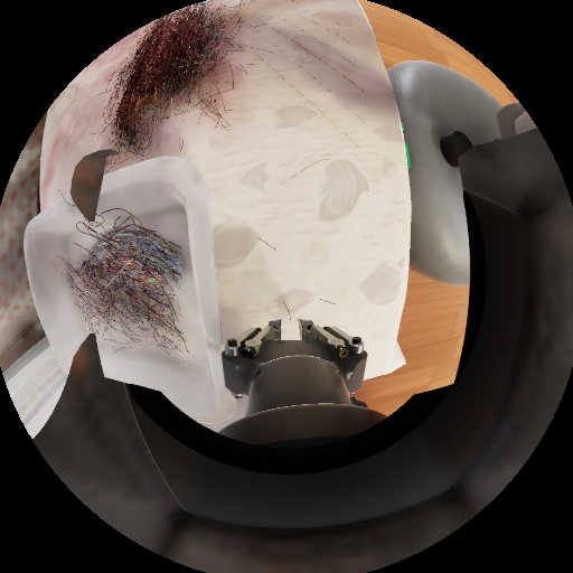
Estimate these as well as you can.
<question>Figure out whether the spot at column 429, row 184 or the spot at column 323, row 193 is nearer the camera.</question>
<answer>The spot at column 323, row 193</answer>
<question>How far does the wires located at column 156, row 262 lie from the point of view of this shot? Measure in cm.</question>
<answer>20.4 cm</answer>
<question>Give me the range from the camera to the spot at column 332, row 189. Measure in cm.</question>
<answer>19.9 cm</answer>
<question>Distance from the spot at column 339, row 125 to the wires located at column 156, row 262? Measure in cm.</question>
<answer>26.1 cm</answer>
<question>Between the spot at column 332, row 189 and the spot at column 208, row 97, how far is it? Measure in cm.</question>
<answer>19.0 cm</answer>
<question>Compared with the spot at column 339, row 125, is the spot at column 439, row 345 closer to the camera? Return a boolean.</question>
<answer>False</answer>
